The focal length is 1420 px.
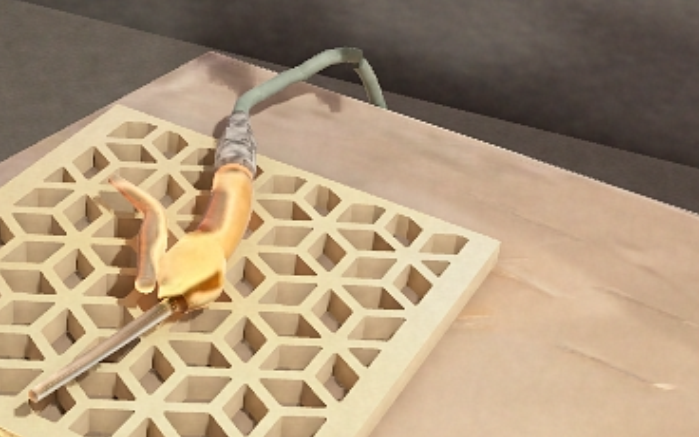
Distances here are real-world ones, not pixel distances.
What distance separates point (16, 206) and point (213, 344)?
0.570ft

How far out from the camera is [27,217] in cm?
84.5

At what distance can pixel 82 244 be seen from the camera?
2.701 ft

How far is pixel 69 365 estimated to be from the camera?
0.701 meters

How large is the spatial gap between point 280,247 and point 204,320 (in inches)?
2.97

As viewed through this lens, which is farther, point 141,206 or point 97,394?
point 141,206

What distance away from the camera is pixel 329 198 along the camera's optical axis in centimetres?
90.3

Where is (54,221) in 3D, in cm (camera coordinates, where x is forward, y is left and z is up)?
(84.4, 17.6, -0.2)

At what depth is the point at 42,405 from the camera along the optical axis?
0.726m

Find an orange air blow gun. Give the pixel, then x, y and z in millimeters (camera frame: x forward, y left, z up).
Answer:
[187,276], at (757, 87, -31)

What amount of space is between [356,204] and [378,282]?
81 mm

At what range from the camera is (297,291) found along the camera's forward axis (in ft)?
2.687

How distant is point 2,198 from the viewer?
2.797 ft

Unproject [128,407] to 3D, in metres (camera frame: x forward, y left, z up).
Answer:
(0.714, 0.111, -0.095)

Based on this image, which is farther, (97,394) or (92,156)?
(92,156)

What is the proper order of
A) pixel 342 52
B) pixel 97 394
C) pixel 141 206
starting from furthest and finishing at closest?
pixel 342 52 > pixel 141 206 > pixel 97 394

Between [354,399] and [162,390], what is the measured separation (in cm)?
9.9

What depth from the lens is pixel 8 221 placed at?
83.4cm
